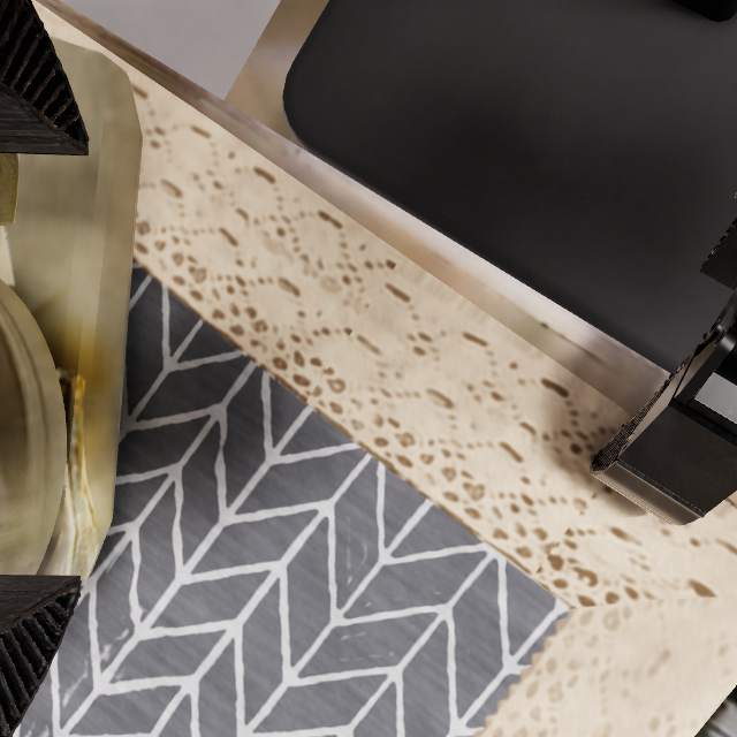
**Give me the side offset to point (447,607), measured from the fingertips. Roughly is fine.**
4 in to the right

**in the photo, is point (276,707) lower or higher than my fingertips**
Lower

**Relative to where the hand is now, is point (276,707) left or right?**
Right

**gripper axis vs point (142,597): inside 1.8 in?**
No

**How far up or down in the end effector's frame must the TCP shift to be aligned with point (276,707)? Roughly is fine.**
5 in down

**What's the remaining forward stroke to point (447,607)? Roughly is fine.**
3 in

